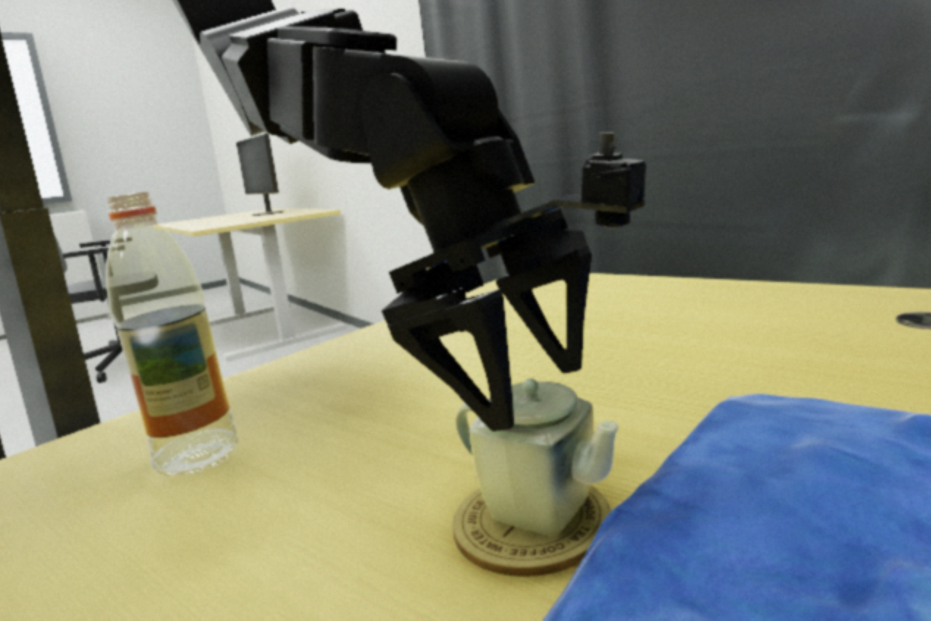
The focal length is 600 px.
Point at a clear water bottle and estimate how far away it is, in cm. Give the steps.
Pixel: (159, 363)
Endpoints: (129, 193), (199, 472)
Apparent size = sqrt((199 - 129)^2 + (472 - 193)^2) = 288 px
Physical size: about 21.8 cm
Distance = focal length * physical size / apparent size = 600 * 21.8 / 288 = 45.4 cm
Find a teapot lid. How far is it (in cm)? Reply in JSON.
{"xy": [527, 401], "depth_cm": 34.7}
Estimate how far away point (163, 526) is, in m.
0.404
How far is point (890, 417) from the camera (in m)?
0.379
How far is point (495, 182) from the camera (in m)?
0.330
